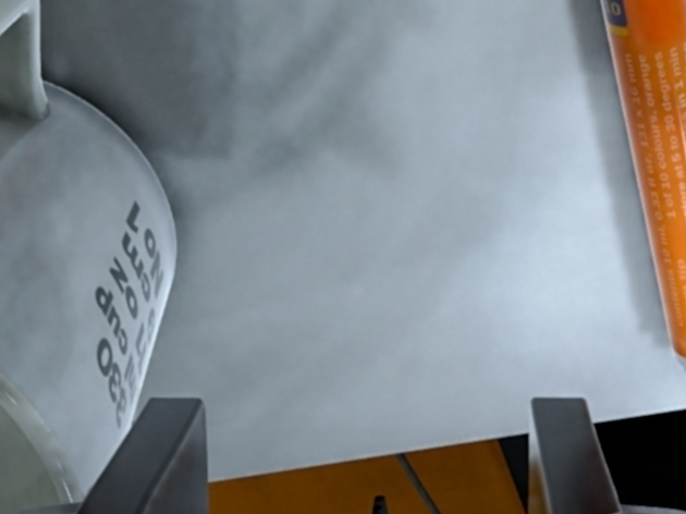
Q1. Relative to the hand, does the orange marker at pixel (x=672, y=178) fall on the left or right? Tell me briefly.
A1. Right for the orange marker at pixel (x=672, y=178).

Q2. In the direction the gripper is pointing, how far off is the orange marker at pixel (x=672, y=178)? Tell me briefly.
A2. Close to 3.3 inches.

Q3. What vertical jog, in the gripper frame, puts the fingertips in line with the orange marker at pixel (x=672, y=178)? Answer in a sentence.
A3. The orange marker at pixel (x=672, y=178) is 0.9 inches up.

